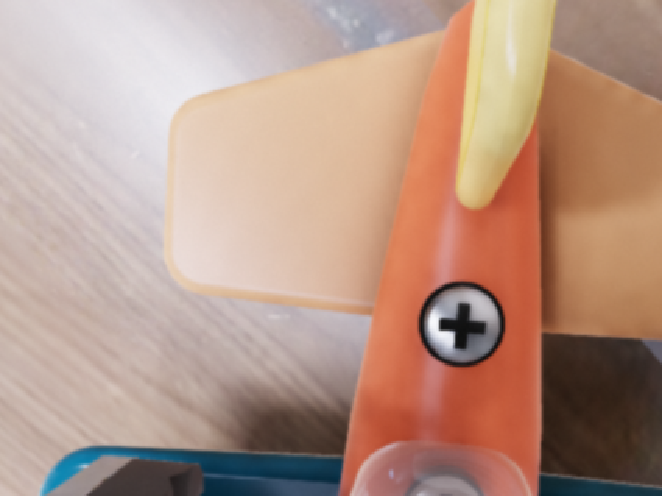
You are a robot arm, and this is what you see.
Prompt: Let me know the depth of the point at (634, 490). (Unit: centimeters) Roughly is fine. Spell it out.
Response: Fifteen centimetres

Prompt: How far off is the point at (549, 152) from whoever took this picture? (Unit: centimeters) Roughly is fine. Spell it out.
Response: Twelve centimetres

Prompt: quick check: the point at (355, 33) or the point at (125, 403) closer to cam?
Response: The point at (355, 33)

